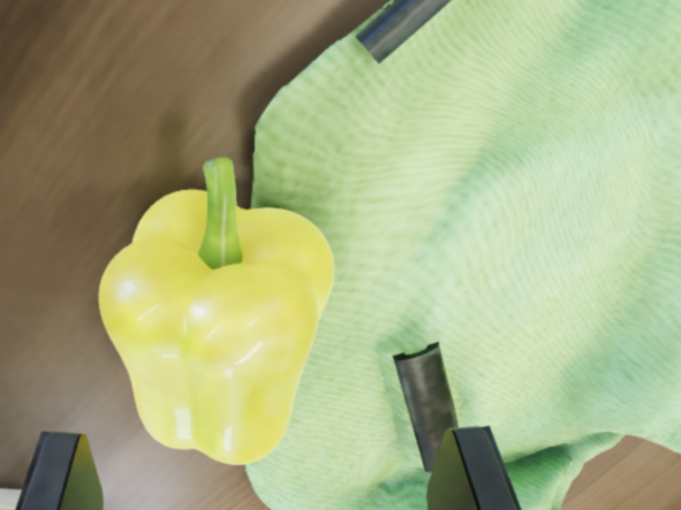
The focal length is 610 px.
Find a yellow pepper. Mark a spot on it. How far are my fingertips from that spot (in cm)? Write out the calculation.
Where the fingertips would meet: pixel (267, 453), depth ≈ 10.2 cm
Yellow pepper: pixel (184, 295), depth ≈ 10.7 cm
Forward = object depth - fingertip depth = 10.7 - 10.2 = 0.5 cm
Right of the fingertips ≈ -1.5 cm
Down from the fingertips ≈ -2.9 cm
Total distance = √(forward² + right² + down²) = √(0.5² + (-1.5)² + (-2.9)²) = 3.3 cm
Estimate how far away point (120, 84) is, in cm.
13.2
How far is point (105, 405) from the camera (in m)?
0.171
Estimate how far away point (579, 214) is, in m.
0.132
